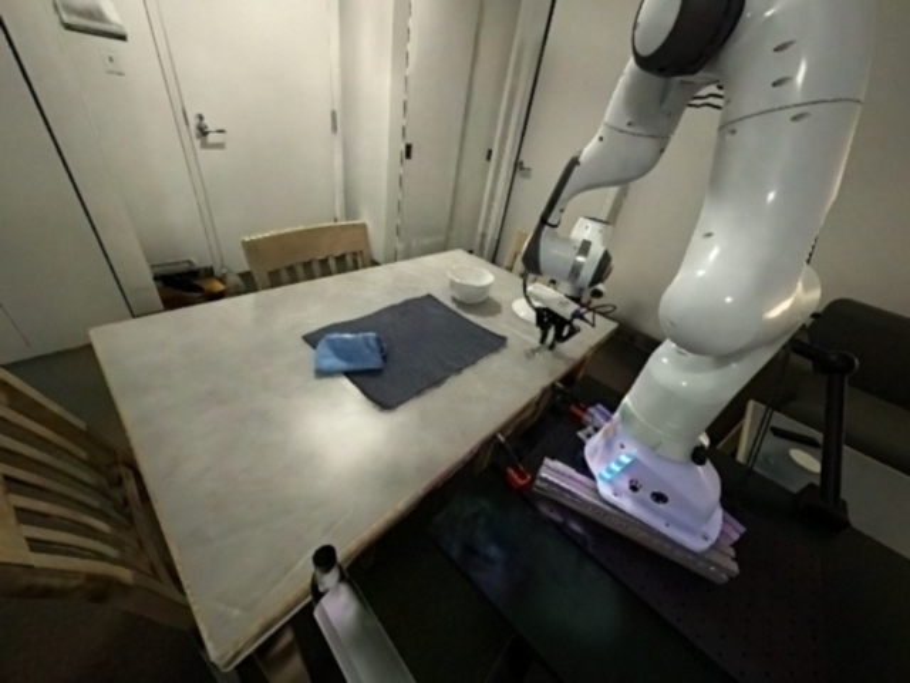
how long the blue cloth at (330, 352) in real life
(in m)
In real life, the blue cloth at (330, 352) is about 0.154 m long.

Give me the depth of the chair at (283, 252). (in m)
The z-distance from the camera to the chair at (283, 252) is 1.021 m.

Any idea how wide the white bowl at (464, 285) is? (in m)
Width-wise, the white bowl at (464, 285) comes in at 0.137 m.

How much is the width of the blue cloth at (330, 352)? (in m)
The blue cloth at (330, 352) is roughly 0.081 m across.

Which is closer to where the photo was taken from, the dark blue placemat at (440, 347) or the white bowl at (464, 285)?
Between the white bowl at (464, 285) and the dark blue placemat at (440, 347), the nearer to the camera turns out to be the dark blue placemat.

